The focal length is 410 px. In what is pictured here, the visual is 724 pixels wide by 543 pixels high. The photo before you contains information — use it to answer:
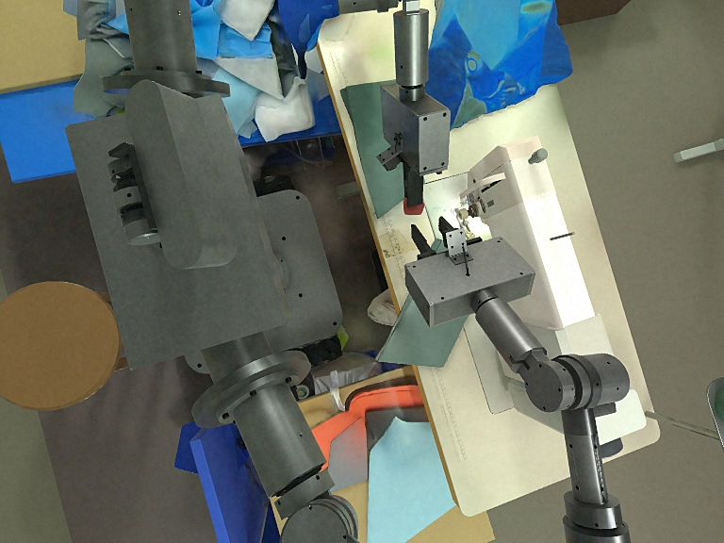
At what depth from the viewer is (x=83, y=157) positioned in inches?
18.43

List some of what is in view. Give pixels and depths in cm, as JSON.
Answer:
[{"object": "dark blue fabric", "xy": [295, 18], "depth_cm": 88.2}]

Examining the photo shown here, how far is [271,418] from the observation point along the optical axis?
510mm

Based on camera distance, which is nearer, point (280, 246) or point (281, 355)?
point (281, 355)

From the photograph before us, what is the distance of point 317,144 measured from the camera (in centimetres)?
138.3

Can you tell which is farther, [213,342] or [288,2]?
[288,2]

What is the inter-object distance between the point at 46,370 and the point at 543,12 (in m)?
1.462

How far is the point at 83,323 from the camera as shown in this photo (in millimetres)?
1017

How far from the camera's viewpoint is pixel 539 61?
929 mm

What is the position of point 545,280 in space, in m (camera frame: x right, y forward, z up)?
(0.286, 0.633, -0.014)

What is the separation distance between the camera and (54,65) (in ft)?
3.294

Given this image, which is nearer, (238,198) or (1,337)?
(238,198)

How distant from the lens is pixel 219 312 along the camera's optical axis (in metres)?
0.474

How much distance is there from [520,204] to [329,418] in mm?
711

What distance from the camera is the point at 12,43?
0.996 metres

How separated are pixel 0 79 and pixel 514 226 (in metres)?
1.235

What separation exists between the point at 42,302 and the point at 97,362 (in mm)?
201

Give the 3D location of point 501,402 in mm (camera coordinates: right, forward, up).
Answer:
(299, 868, -279)
